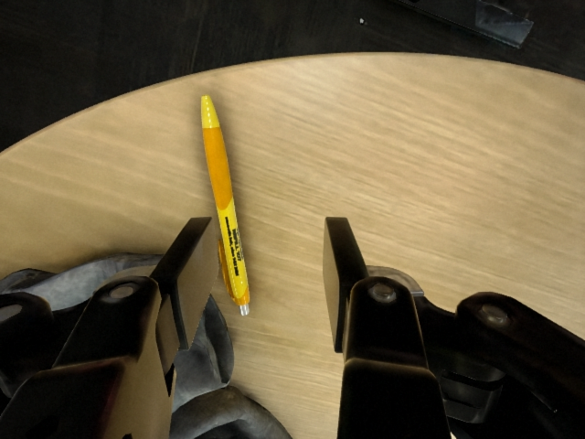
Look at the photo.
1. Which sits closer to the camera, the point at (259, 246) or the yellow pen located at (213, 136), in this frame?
the yellow pen located at (213, 136)
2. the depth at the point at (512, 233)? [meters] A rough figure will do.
around 0.20 m
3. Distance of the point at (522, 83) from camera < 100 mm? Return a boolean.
false
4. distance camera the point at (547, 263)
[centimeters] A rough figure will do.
around 21 cm
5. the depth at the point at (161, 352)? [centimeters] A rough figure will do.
around 7 cm
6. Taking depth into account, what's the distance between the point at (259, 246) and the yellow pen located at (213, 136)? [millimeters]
around 74 mm
